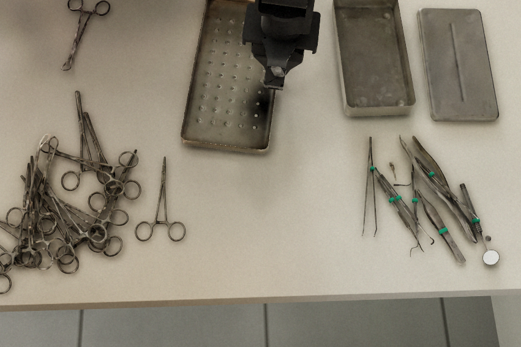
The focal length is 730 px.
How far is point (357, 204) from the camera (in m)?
1.016
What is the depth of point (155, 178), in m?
1.008
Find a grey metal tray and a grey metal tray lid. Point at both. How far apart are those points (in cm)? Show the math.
Grey metal tray: at (376, 30), depth ≈ 114.5 cm
Grey metal tray lid: at (453, 90), depth ≈ 109.8 cm
Gap across the image ≈ 14.8 cm
Depth gap = 114.5 − 109.8 = 4.7 cm
Distance = √(gap across the image² + depth gap²) = √(14.8² + 4.7²) = 15.5 cm
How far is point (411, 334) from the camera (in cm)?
171.6
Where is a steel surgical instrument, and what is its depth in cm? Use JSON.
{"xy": [51, 194], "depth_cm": 97.5}
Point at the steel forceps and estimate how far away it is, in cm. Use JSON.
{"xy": [462, 218], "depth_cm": 100.6}
